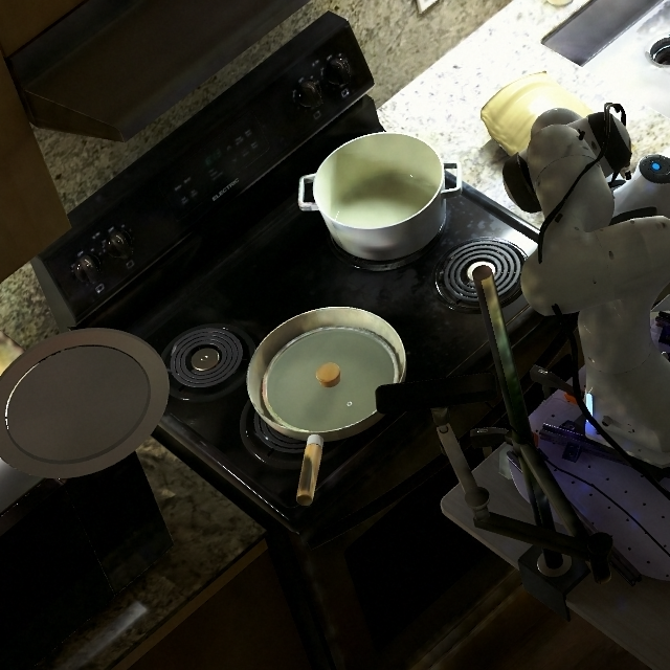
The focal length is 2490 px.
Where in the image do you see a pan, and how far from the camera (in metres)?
(267, 354), 4.508 metres

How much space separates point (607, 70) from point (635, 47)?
84mm

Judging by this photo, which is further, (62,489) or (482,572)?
(482,572)

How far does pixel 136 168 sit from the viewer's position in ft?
14.856

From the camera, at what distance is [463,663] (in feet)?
16.210

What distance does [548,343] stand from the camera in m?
4.571

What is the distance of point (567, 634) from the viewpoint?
16.798 ft

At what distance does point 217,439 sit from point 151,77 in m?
0.807

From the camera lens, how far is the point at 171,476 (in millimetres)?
4495

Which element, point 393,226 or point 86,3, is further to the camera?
point 393,226

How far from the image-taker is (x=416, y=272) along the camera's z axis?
461.6 centimetres

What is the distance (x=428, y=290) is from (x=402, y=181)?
0.271m

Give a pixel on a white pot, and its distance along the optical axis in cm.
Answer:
[353, 194], 475.0 cm

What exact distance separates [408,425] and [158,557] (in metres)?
0.495

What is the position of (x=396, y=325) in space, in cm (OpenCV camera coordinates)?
(11.2, -1.8, 454.3)

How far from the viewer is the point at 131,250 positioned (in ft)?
14.743

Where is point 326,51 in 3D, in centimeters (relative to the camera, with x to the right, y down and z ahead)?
(-1.7, -52.9, 466.0)

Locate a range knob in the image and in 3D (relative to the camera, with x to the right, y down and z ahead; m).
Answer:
(84, 270), at (-0.449, -0.115, 4.464)

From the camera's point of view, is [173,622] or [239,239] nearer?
[173,622]

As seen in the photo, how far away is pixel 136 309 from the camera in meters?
4.630
